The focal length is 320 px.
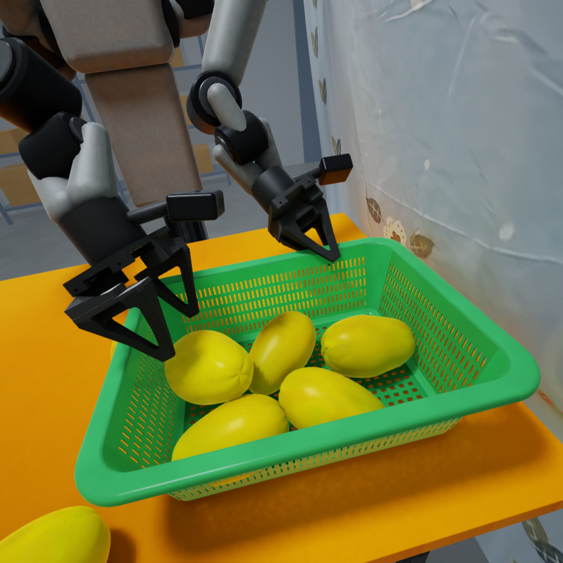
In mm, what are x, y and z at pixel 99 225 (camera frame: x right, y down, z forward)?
(-152, -47, 265)

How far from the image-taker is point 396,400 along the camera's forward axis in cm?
33.7

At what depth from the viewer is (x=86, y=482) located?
0.204 m

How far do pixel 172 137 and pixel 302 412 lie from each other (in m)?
0.648

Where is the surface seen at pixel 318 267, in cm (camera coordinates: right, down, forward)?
(5.0, -1.9, 42.4)

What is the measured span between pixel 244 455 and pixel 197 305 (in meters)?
0.194

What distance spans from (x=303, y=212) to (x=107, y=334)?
25.6cm

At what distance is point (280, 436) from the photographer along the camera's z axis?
214mm

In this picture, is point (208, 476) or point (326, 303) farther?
point (326, 303)

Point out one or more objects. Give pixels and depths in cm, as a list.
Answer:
- green plastic basket [118, 470]: 22.2 cm

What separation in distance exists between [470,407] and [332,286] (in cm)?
24.1

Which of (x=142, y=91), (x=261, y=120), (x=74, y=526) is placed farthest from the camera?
(x=142, y=91)

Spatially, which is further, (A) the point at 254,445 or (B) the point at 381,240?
(B) the point at 381,240

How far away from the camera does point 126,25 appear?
561 millimetres

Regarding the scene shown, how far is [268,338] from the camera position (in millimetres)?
349

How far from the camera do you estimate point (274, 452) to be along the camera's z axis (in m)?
0.205

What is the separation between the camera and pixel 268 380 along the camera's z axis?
0.334m

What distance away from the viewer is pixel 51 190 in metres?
0.269
